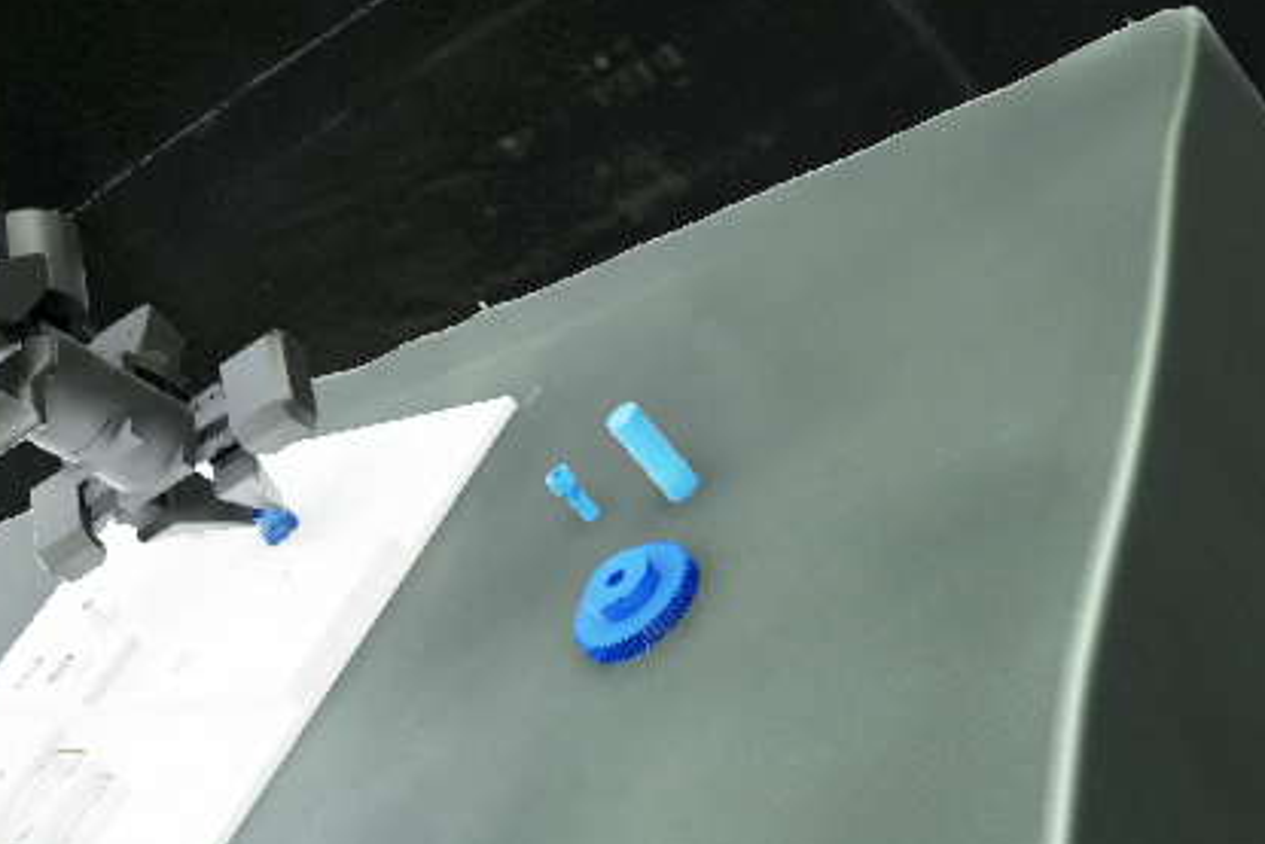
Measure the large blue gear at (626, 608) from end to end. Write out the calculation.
Physical span ≈ 6.2 cm
Endpoints: (585, 650), (685, 550)
Apparent span = √((685 − 585)² + (650 − 550)²) = 141 px
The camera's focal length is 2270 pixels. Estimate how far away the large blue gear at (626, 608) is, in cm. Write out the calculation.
Depth = focal length × physical span / apparent span = 2270 × 6.2 / 141 = 99.8 cm
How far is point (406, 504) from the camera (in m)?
1.231
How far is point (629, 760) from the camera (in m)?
0.917
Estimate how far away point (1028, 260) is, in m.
1.016
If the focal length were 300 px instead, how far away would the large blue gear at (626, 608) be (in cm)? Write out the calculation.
Depth = focal length × physical span / apparent span = 300 × 6.2 / 141 = 13.2 cm
